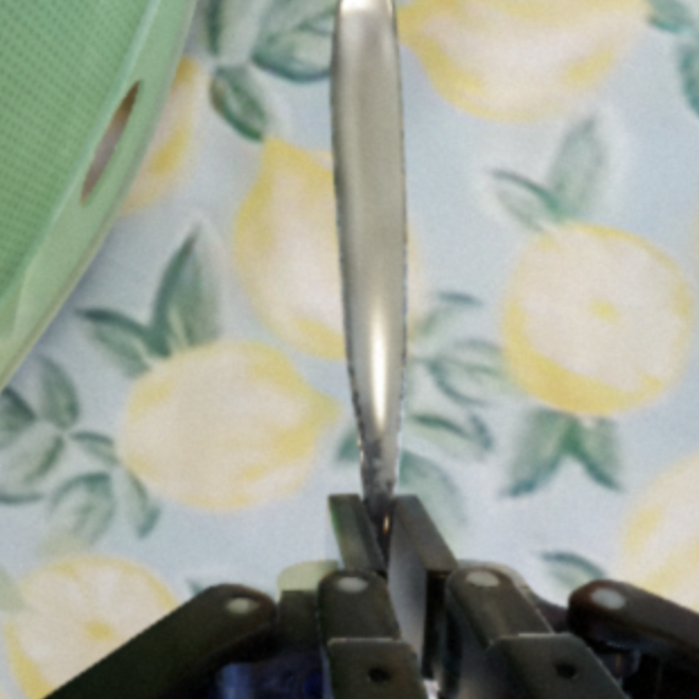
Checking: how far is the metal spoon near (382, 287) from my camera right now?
0.17 meters
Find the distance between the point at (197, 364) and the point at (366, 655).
0.21 meters
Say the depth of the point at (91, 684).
0.10 meters
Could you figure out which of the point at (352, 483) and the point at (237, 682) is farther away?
the point at (352, 483)
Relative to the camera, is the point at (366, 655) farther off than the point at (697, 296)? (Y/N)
N
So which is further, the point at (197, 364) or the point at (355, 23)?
the point at (197, 364)
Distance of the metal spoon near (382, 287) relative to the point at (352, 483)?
0.16 meters
